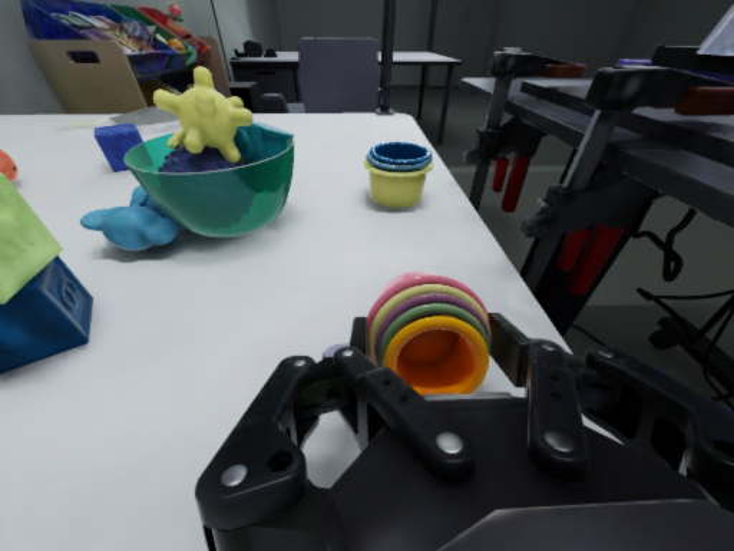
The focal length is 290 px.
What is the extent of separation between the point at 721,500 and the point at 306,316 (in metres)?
0.207

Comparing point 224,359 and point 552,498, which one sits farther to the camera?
point 224,359

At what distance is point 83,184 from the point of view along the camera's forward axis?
42.2 cm

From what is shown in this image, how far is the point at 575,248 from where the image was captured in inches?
10.86

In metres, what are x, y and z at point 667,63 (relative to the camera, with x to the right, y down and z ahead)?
(0.311, -0.219, 0.304)

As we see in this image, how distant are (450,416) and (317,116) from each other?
0.820 metres

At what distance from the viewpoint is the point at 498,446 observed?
0.074 m

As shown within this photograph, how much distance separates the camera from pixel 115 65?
3.193 feet

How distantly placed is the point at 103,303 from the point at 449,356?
271mm

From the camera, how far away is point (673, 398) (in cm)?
8.6

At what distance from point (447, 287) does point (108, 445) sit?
0.198 meters

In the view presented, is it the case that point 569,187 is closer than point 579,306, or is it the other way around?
point 569,187

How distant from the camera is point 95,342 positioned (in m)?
0.209

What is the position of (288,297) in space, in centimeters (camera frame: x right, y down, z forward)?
(-6.5, 1.8, 24.4)

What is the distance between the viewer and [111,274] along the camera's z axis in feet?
0.874

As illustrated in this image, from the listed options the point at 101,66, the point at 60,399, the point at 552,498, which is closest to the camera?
the point at 552,498

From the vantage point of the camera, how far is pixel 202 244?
30.4cm

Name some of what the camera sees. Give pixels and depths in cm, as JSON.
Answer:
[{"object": "large green bowl", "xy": [197, 210], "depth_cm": 25.6}, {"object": "red stacking cup", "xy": [392, 290], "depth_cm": 15.3}, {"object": "yellow spiky toy", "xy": [217, 118], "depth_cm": 25.0}]
